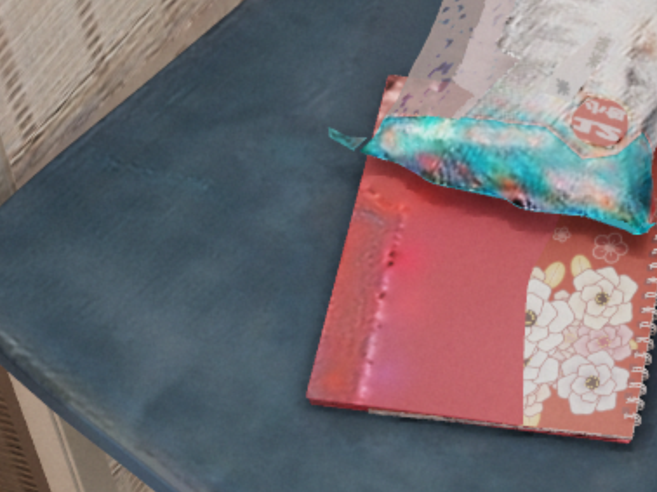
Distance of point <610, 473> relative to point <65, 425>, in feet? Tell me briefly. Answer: Around 1.6 feet, point to point.
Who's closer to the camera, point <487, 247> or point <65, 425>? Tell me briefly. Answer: Point <487, 247>, I think.
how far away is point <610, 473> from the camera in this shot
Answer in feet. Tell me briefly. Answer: About 5.7 feet.
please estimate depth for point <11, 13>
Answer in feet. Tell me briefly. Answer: Maybe 6.0 feet.
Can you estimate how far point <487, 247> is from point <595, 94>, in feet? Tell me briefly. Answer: About 0.3 feet, straight-line.
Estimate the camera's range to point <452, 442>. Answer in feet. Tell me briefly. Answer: About 5.8 feet.
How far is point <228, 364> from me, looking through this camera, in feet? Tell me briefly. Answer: It's 5.9 feet away.
